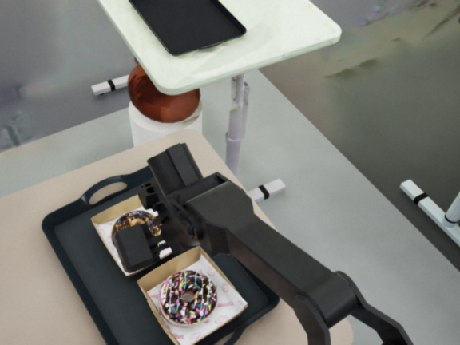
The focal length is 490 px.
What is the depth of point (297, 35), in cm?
145.1
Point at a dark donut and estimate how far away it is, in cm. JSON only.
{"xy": [168, 303], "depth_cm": 81.1}
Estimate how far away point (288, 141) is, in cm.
235.7
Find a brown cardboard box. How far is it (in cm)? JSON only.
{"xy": [153, 278], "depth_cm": 85.8}
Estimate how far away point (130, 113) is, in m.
1.716
